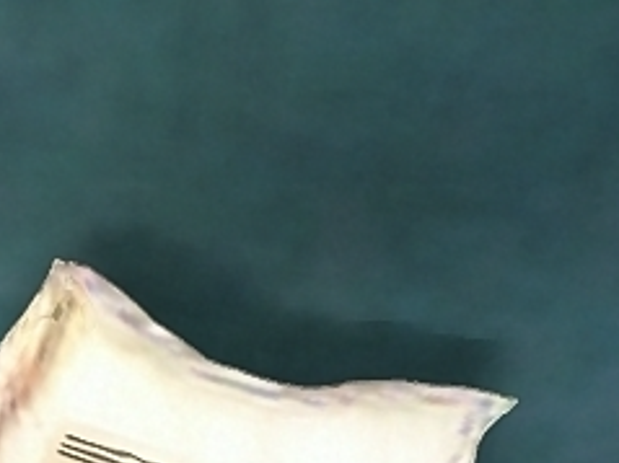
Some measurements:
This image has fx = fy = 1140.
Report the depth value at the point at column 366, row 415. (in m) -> approximately 0.215 meters
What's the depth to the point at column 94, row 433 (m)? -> approximately 0.206 meters
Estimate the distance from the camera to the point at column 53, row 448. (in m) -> approximately 0.206 meters
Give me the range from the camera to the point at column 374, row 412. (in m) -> approximately 0.215 meters
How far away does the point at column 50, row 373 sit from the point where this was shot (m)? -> approximately 0.204 meters
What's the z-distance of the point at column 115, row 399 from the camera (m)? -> approximately 0.204 meters
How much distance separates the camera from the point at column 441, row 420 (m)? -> approximately 0.219 meters
